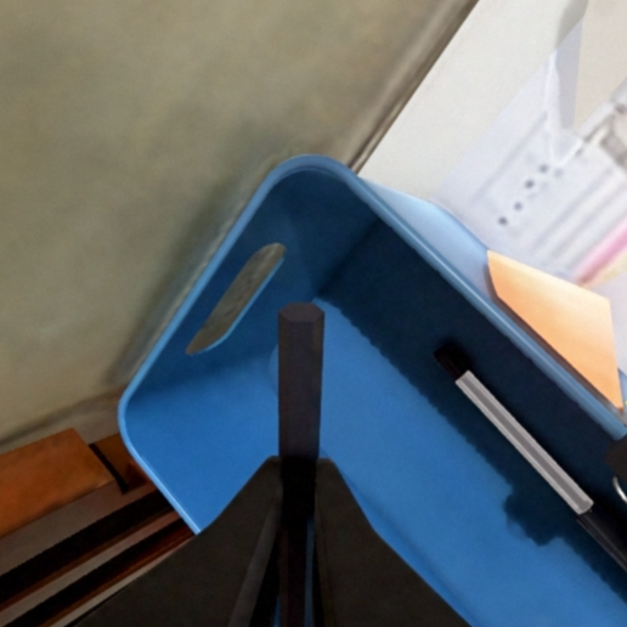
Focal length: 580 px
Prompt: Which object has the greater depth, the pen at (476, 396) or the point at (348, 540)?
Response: My answer is the pen at (476, 396).

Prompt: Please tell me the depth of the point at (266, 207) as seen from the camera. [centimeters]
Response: Somewhere near 20.3 cm.

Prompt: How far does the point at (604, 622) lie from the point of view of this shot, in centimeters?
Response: It's roughly 26.0 cm from the lens.

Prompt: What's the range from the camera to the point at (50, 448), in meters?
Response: 0.235 m.

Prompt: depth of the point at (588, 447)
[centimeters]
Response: Depth: 24.8 cm.

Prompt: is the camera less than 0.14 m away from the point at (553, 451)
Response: no

